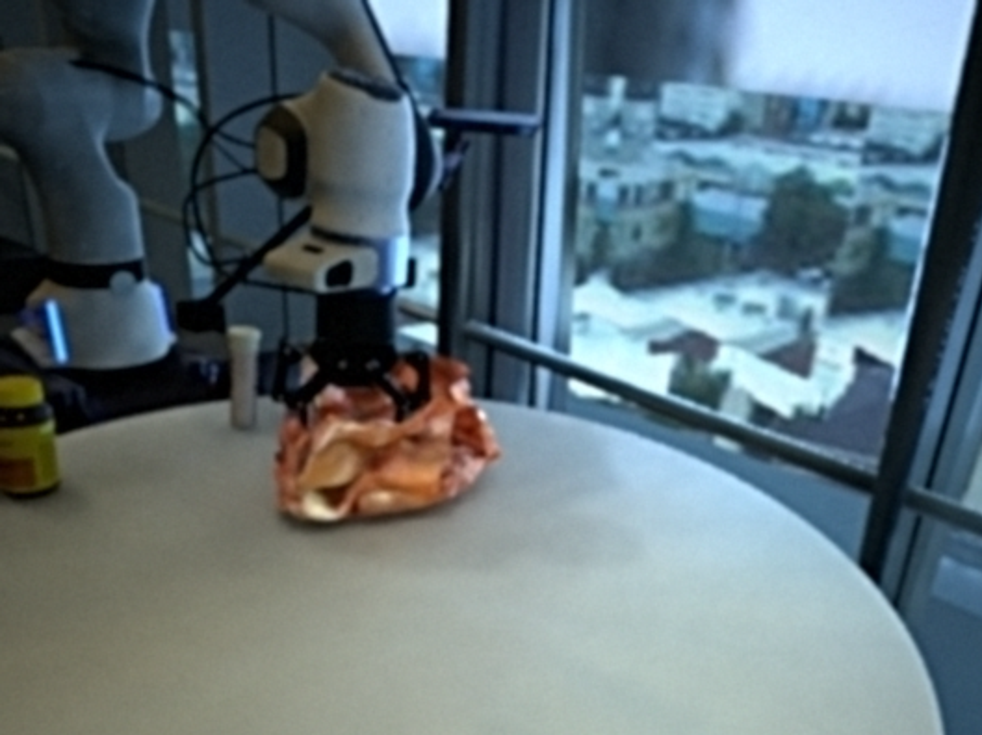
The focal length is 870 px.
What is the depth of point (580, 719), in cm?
62.5
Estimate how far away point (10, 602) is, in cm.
66.7
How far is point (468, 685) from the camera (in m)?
0.644
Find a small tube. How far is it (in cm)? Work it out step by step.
Location: (245, 390)
Endpoints: (244, 351), (244, 430)
Size in pixels = 430 - 351 = 79 px
Actual size: about 9.4 cm
Distance from the camera = focal length * actual size / size in pixels = 870 * 9.4 / 79 = 103.5 cm
